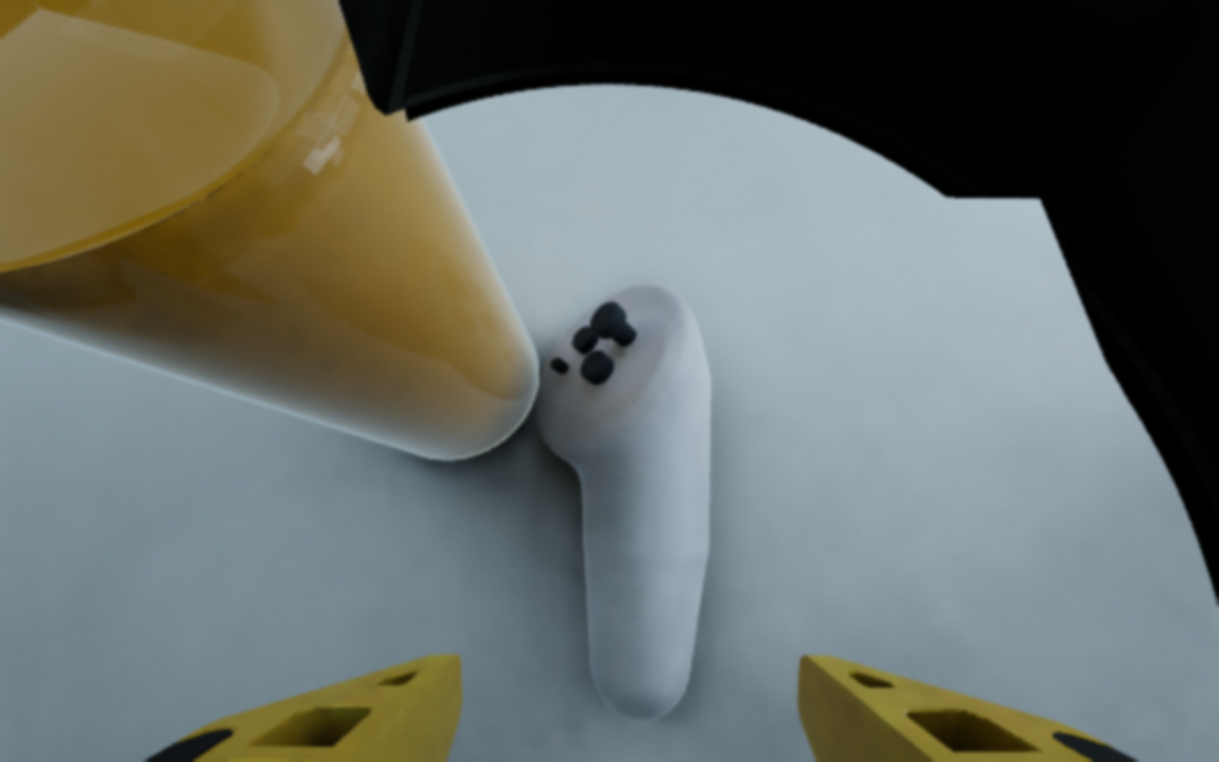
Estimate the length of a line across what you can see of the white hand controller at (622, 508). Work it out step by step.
True size ≈ 12.8 cm
Edge pixels: (622, 288), (622, 714)
Apparent size = 714 - 288 = 426 px
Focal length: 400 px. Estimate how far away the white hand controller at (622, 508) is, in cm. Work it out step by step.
Distance = focal length · true size / apparent size = 400 · 12.8 / 426 = 12.0 cm
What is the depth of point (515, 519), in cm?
14.7
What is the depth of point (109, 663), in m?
0.13
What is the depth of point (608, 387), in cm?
12.3
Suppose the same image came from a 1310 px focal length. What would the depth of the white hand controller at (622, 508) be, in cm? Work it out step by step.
Distance = focal length · true size / apparent size = 1310 · 12.8 / 426 = 39.4 cm
